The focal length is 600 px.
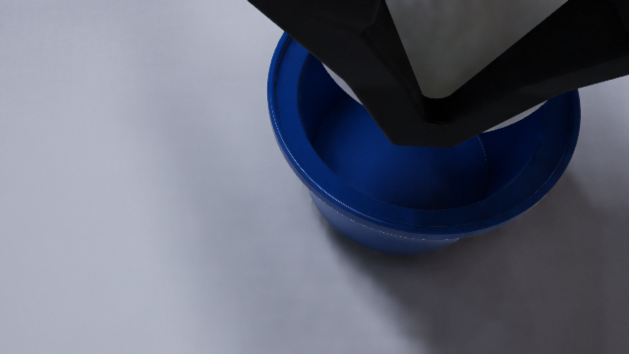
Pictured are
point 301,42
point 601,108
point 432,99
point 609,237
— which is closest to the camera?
point 301,42

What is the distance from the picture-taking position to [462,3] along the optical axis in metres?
0.112

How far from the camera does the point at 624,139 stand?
20.5 cm

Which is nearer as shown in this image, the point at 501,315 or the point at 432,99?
the point at 432,99

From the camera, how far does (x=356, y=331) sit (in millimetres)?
175

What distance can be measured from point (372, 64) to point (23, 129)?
0.514ft

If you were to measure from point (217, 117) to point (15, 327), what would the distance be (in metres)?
0.089

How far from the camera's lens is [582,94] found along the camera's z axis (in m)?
0.213

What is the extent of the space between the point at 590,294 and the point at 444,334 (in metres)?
0.047

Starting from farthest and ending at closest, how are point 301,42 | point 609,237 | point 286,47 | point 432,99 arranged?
point 609,237 > point 286,47 > point 432,99 > point 301,42

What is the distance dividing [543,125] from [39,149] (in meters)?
0.157

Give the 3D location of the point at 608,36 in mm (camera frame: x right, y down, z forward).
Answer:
(40, -19, 81)

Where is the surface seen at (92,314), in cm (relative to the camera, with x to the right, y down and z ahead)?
(-6.5, 4.0, 17.6)

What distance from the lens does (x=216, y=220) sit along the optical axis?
0.620 ft

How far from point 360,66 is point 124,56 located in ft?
0.493

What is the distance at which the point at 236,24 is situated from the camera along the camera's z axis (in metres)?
0.223

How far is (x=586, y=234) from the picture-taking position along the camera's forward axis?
7.47 inches

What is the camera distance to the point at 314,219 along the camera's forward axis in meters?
0.190

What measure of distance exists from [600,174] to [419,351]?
0.087 metres

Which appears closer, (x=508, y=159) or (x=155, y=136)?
(x=508, y=159)

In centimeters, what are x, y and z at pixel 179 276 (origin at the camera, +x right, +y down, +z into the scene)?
(-4.1, 3.0, 18.1)

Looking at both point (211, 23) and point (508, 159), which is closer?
point (508, 159)

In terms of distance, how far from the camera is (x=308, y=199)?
0.193 metres
